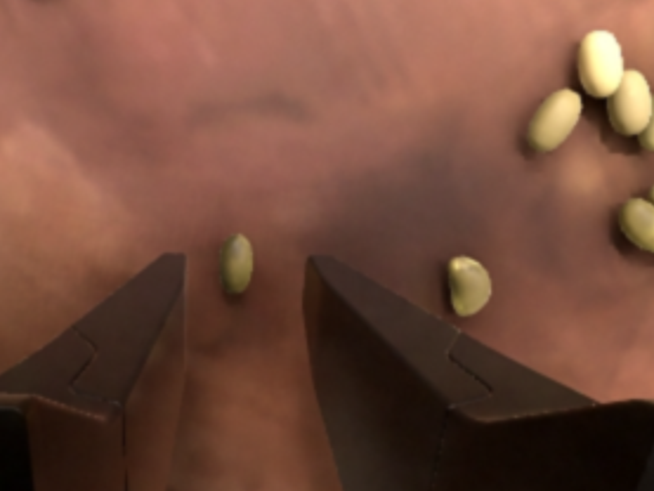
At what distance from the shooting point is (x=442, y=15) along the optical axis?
118 mm

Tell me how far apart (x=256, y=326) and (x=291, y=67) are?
4.9 centimetres

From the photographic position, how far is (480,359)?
0.240 feet

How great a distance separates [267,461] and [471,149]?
0.239 feet

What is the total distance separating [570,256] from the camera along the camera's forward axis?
5.30 inches

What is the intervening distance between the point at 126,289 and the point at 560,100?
0.082 m

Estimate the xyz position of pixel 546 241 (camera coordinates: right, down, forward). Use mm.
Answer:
(40, -1, 133)

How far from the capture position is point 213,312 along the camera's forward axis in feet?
0.406

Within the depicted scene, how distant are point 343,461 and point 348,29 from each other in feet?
0.235

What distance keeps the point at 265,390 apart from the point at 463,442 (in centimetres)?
7.5

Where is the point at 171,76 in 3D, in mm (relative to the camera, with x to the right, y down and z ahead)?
(-28, -30, 111)

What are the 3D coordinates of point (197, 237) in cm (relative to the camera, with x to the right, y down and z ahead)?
(-2.5, -0.2, 11.9)

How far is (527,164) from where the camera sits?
0.421 feet

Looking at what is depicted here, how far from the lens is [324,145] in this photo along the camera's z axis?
0.120m

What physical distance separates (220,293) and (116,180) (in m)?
0.029

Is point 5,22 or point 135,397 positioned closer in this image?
point 135,397

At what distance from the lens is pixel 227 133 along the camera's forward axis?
0.116 meters

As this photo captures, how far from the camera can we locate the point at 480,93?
0.404 ft

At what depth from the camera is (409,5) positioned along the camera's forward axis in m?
0.117
